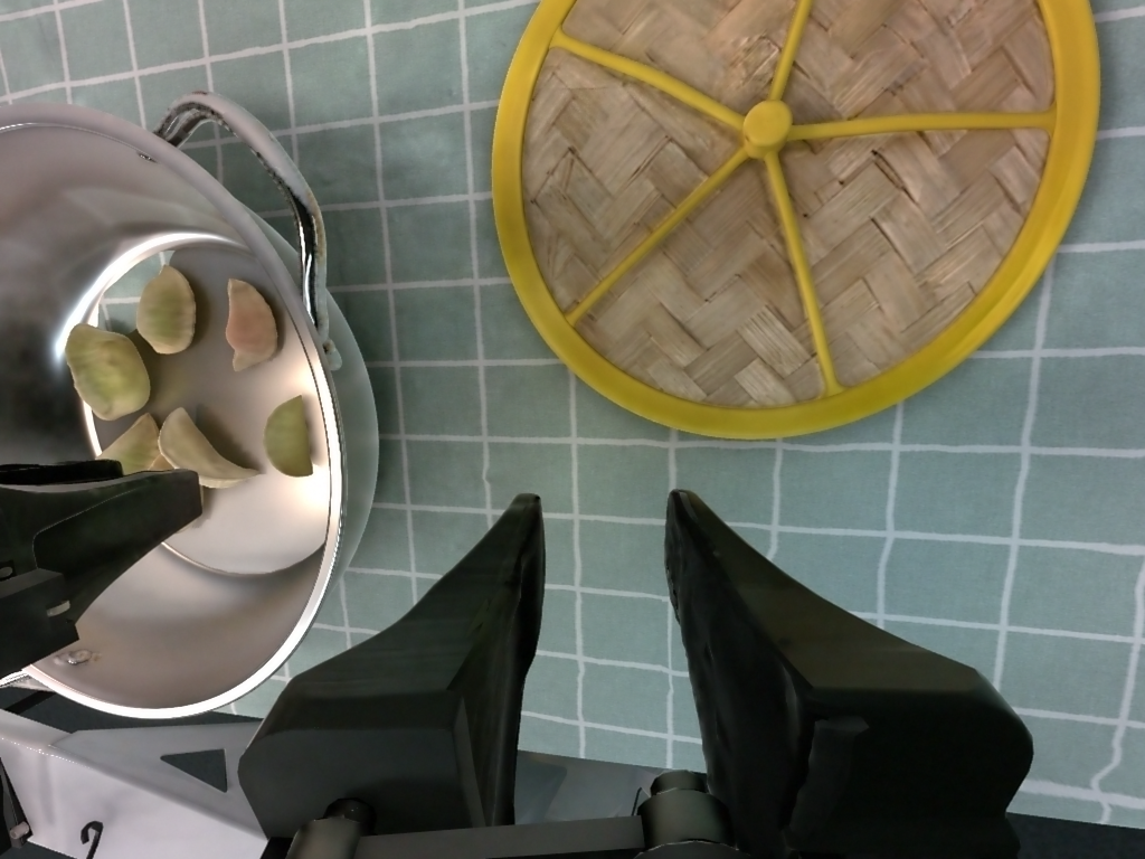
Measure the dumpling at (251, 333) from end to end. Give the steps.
Physical size ≈ 4.4 cm
Edge pixels: (251, 285), (251, 366)
Size in the image = 366 - 285 = 81 px
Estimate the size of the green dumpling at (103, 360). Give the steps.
Physical size ≈ 5.6 cm
Edge pixels: (88, 323), (125, 414)
Size in the image = √((125 - 88)² + (414 - 323)²) = 98 px
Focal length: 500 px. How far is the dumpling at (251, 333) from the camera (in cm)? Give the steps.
Depth = focal length × physical size / size in the image = 500 × 4.4 / 81 = 27.2 cm
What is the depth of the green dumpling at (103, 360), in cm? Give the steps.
Depth = focal length × physical size / size in the image = 500 × 5.6 / 98 = 28.6 cm
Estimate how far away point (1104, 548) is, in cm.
20.5
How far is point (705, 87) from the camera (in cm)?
18.1
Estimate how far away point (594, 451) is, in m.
0.248
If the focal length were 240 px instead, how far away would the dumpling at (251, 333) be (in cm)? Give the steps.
Depth = focal length × physical size / size in the image = 240 × 4.4 / 81 = 13.0 cm
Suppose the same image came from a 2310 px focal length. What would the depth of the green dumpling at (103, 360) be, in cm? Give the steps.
Depth = focal length × physical size / size in the image = 2310 × 5.6 / 98 = 132.0 cm
